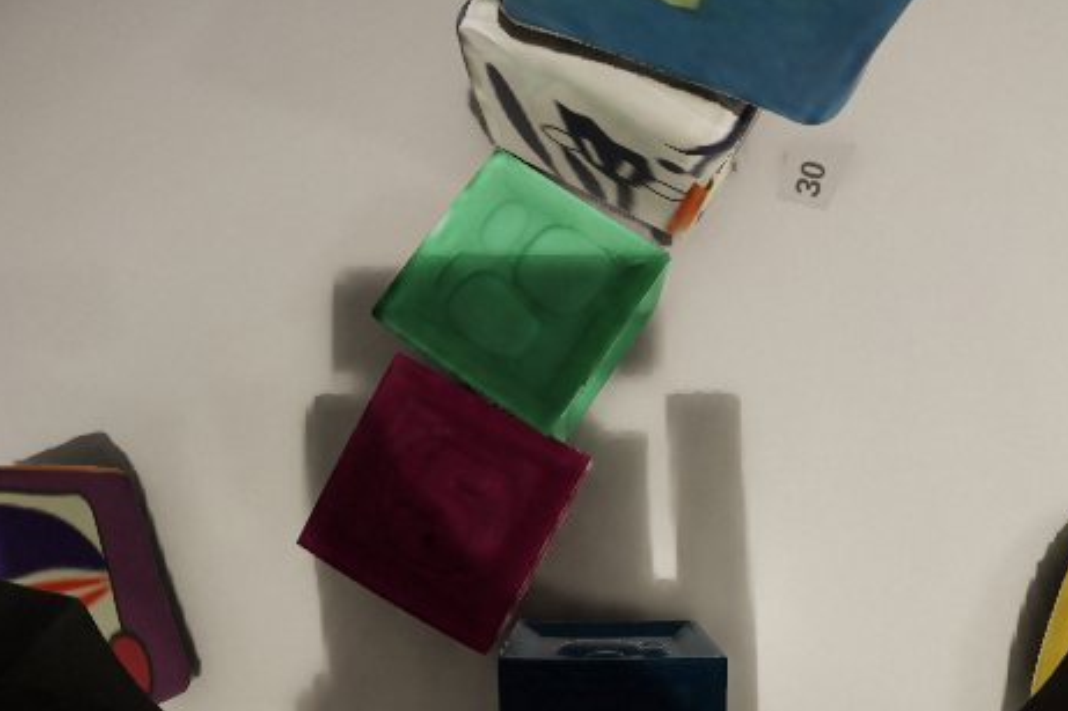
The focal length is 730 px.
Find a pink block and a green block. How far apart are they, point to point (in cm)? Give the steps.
Pink block: pixel (441, 496), depth ~ 16.7 cm
Green block: pixel (529, 258), depth ~ 18.1 cm
Offset across the image ~ 6.0 cm
Depth offset = 18.1 - 16.7 = 1.4 cm
Distance = sqrt(offset across the image**2 + depth offset**2) = sqrt(6.0**2 + 1.4**2) = 6.2 cm
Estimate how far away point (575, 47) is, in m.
0.166
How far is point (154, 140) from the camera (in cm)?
24.3
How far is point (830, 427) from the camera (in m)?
0.225
